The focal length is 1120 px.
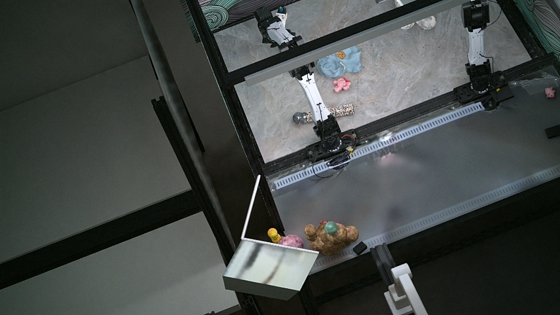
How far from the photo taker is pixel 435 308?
463.7 centimetres

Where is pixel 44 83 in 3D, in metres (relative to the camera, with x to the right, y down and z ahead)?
(-0.973, -0.303, 4.619)

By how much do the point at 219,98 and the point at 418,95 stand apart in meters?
1.398

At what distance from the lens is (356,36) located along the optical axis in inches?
129.84

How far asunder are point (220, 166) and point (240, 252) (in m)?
1.635

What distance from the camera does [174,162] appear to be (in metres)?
4.334

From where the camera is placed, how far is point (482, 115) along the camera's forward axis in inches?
165.11

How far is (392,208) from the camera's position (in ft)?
13.288

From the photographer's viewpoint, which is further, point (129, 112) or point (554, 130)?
point (129, 112)

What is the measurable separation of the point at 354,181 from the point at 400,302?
0.580 metres

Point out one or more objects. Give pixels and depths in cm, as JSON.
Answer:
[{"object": "speckled cylinder", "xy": [338, 109], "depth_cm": 427.8}, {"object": "brown plush toy", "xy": [333, 241], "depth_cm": 387.8}]

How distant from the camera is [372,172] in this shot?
163.22 inches

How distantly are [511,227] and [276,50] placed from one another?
47.52 inches

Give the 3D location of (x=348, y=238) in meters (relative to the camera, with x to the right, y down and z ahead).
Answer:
(0.241, 0.285, 3.929)

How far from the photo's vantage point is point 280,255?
3582 mm

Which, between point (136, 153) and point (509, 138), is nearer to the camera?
point (509, 138)

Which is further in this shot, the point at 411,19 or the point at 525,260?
the point at 525,260

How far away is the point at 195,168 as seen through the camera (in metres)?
3.561
